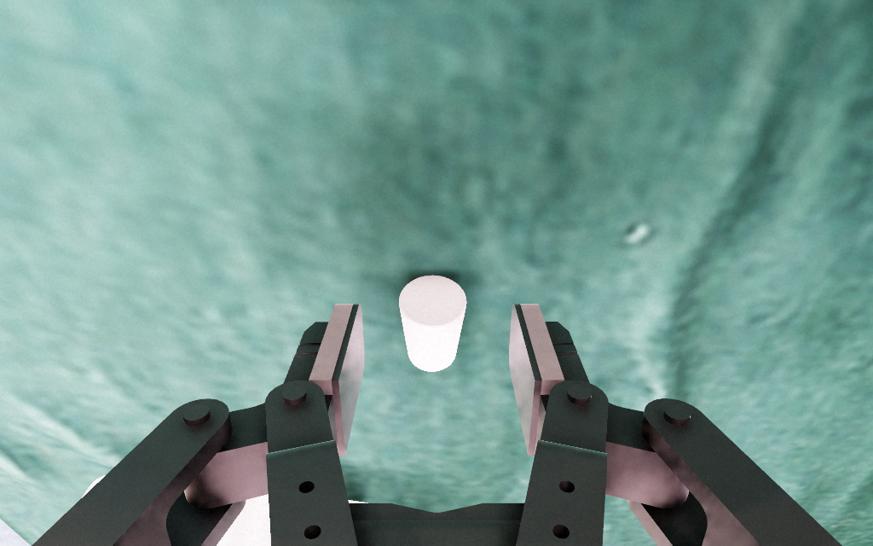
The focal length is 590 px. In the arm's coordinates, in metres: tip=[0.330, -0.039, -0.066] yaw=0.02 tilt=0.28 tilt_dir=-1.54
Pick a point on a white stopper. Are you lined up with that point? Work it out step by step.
White stopper: at (436, 300)
Going straight down, the gripper lands at: (436, 305)
Offset right in the picture ≈ 0.000 m
Offset up in the picture ≈ 0.000 m
Picture right, in the arm's axes = (cos(yaw), sin(yaw)) = (cos(0.02), sin(0.02)) = (1.000, 0.020)
Picture up, in the arm's axes = (-sin(yaw), cos(yaw)) = (-0.020, 1.000)
Move = offset right × picture right + offset up × picture up = 0.000 × (1.000, 0.020) + 0.000 × (-0.020, 1.000) = (0.000, 0.000) m
New position = tip + move = (0.330, -0.039) + (0.000, 0.000) = (0.330, -0.039) m
Length of the move = √(0.000² + 0.000²) = 0.000 m
Lined up (within 0.02 m)? 0.000 < 0.02, so yes
